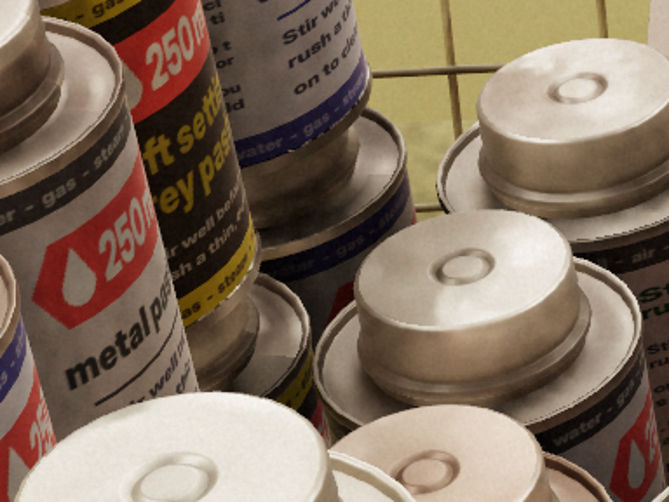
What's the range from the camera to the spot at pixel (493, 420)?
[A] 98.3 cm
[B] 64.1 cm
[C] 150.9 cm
[B]
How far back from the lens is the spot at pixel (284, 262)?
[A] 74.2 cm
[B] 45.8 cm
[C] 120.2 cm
[A]
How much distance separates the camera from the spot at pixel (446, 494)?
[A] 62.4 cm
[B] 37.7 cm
[A]
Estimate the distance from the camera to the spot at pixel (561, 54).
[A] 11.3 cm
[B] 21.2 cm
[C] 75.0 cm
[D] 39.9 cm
[C]
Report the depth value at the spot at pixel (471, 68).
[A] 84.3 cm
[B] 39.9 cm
[A]
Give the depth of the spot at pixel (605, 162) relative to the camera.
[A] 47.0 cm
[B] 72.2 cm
[B]
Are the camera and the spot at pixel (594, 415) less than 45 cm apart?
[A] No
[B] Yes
[A]
